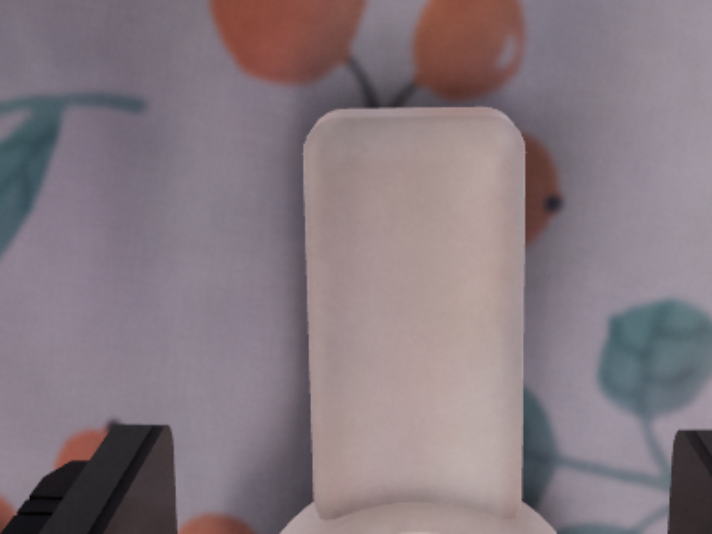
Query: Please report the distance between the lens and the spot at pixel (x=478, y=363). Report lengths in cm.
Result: 18.4 cm
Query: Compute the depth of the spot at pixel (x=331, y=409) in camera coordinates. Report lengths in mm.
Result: 187 mm
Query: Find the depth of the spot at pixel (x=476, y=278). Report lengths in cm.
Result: 18.1 cm
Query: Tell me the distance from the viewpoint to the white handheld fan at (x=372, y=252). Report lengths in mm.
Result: 180 mm
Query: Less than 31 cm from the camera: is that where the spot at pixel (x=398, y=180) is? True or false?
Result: True
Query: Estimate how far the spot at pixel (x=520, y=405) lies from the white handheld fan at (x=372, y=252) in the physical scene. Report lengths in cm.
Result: 3.6 cm
